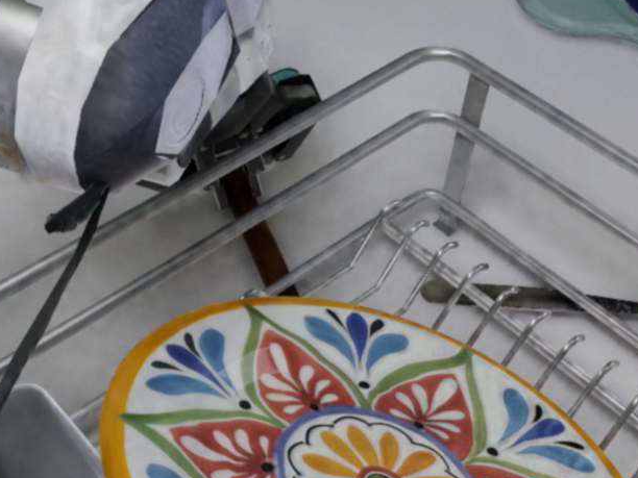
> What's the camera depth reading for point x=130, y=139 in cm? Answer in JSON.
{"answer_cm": 41.0}
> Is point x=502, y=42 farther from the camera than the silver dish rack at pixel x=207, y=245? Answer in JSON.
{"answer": true}
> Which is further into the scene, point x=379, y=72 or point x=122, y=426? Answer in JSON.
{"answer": "point x=379, y=72"}
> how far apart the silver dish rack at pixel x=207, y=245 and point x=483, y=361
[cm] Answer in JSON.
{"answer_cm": 16.6}
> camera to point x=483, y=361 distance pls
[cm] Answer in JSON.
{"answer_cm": 58.0}
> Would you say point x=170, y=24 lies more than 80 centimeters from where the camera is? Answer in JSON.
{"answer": false}
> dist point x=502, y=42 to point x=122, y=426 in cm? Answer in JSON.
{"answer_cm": 53.6}
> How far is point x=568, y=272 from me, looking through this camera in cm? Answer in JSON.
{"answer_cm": 68.6}
